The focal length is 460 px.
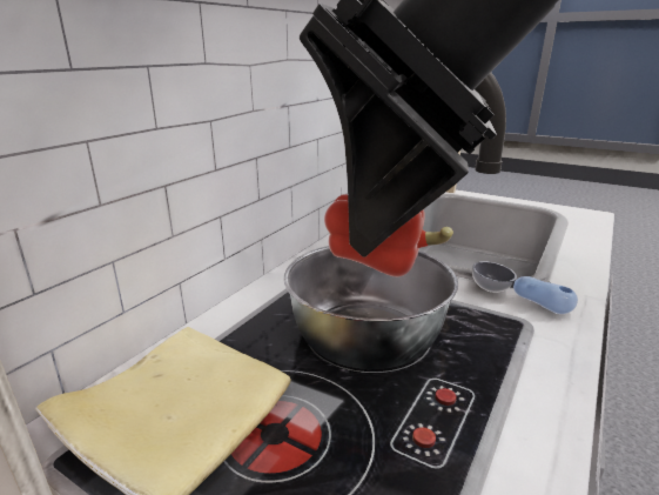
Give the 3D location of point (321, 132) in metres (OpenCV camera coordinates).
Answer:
(-0.009, -0.117, 0.468)

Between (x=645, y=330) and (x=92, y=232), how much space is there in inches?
67.24

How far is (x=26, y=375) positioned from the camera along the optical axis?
0.250 meters

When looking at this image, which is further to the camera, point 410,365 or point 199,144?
point 199,144

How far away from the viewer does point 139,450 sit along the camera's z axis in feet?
0.731

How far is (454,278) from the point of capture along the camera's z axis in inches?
12.32

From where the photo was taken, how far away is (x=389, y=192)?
0.246 m

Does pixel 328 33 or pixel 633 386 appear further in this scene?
pixel 633 386

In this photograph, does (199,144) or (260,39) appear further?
(260,39)

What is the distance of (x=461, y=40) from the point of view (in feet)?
0.689

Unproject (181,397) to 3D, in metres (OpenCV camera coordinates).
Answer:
(-0.085, 0.087, 0.259)

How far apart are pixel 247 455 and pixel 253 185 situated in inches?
8.90

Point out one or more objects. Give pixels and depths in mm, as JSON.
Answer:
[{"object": "yellow cloth", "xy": [189, 414], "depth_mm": 248}]

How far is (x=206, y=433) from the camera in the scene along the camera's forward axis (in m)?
0.233

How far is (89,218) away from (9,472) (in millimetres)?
138

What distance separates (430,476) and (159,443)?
0.137 meters

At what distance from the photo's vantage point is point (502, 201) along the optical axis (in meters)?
0.622

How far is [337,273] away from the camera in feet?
1.221
